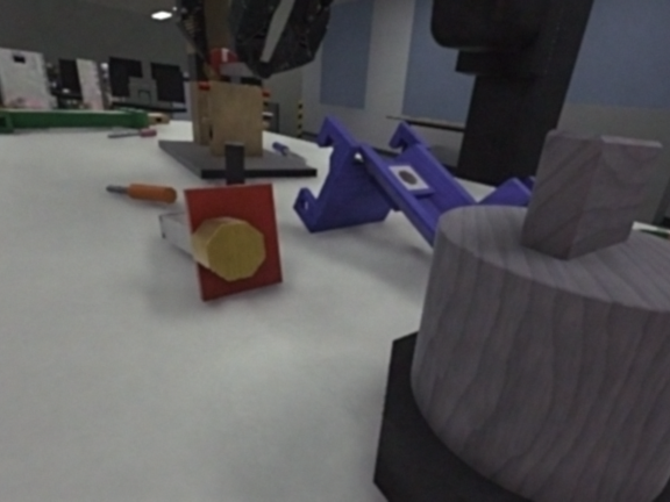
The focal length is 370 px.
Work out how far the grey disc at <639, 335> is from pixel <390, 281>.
About 15.1 cm.
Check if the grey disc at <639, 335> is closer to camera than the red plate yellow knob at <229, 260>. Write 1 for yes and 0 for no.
1
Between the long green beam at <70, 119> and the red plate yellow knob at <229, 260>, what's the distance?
About 65.6 cm.
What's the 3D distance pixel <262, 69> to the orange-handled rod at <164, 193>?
About 17.1 cm.
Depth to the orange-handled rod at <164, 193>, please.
About 28.5 cm.
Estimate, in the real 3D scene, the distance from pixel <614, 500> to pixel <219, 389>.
About 10.4 cm.
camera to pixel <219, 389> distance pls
About 12.0 cm.
